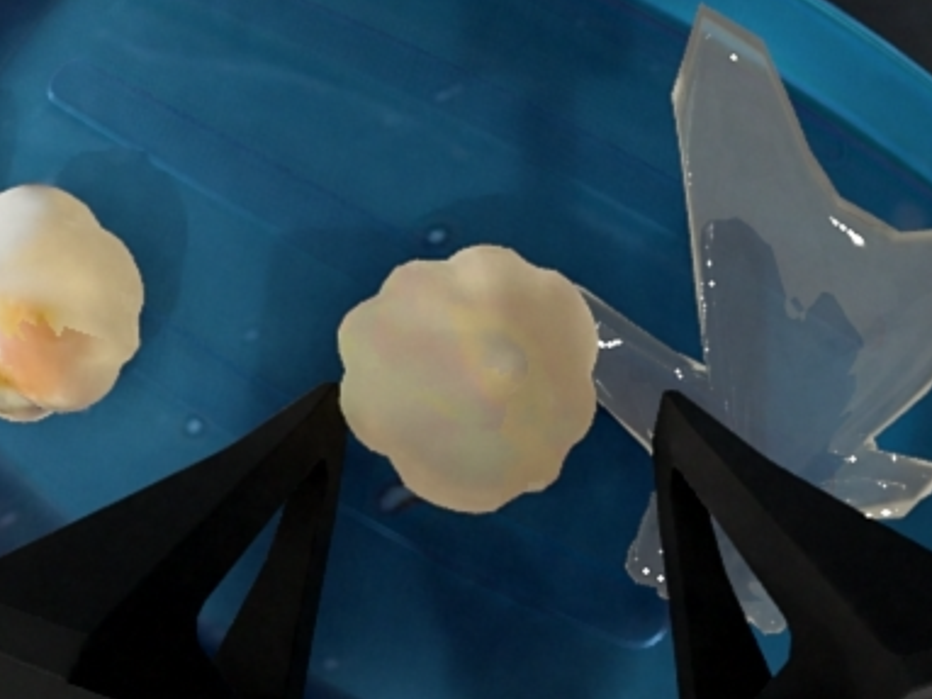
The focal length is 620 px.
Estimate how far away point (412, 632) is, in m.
0.111
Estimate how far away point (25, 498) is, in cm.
10.6
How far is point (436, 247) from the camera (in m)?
0.132
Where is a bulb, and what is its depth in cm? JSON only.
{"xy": [40, 254], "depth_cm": 8.9}
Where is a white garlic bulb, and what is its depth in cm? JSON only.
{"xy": [495, 359], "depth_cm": 8.3}
